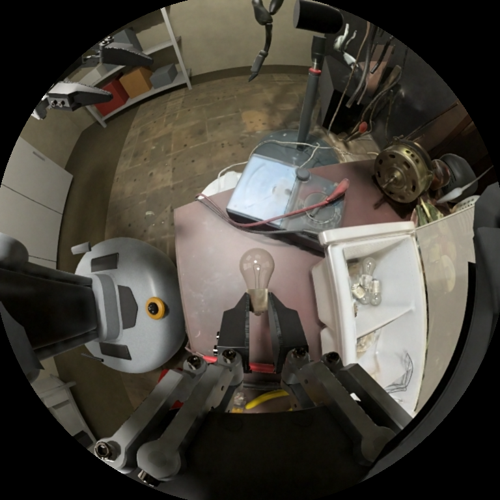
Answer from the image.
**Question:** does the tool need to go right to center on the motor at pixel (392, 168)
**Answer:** yes

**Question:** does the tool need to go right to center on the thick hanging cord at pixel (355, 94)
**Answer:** yes

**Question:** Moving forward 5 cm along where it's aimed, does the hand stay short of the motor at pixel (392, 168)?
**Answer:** yes

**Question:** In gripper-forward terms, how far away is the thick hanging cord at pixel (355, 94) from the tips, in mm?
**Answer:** 127 mm

